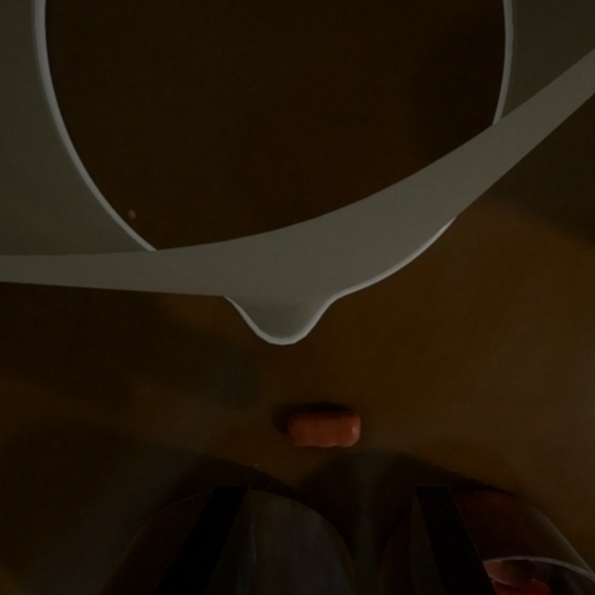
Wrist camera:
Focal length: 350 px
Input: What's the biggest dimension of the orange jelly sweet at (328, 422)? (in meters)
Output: around 0.023 m
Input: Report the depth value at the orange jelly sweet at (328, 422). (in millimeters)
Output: around 111 mm
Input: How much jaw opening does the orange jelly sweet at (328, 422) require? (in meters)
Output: around 0.011 m
